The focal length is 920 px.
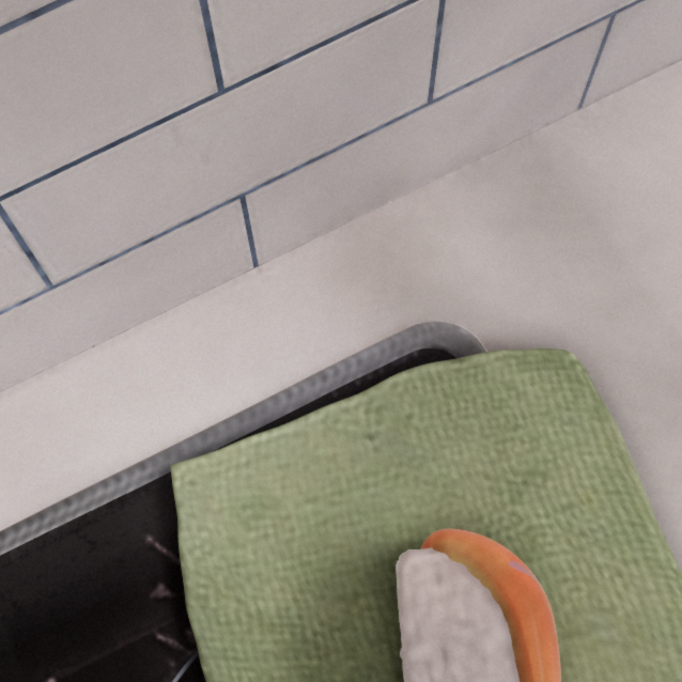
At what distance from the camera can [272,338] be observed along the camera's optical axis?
24.4 cm

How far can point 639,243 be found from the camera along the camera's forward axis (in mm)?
253

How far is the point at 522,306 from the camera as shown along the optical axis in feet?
0.809

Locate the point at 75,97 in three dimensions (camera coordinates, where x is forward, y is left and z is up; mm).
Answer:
(165, 48, 44)

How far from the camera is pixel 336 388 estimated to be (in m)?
0.233

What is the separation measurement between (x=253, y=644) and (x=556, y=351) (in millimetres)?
100

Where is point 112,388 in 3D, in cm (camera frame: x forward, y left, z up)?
(23.9, 6.1, -1.3)

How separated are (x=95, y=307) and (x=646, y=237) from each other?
14.5 centimetres

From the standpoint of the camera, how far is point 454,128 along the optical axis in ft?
0.801

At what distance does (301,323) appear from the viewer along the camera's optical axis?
0.245 metres

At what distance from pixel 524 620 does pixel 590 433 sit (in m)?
0.060

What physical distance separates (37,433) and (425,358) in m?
0.103

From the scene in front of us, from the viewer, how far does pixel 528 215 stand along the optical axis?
0.843ft

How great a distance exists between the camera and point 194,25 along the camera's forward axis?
16.6cm

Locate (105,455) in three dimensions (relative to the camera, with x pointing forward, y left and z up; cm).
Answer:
(23.1, 6.1, -3.0)

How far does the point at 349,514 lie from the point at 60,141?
0.345 feet

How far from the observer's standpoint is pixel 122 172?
18.9 centimetres

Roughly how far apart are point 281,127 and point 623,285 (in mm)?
101
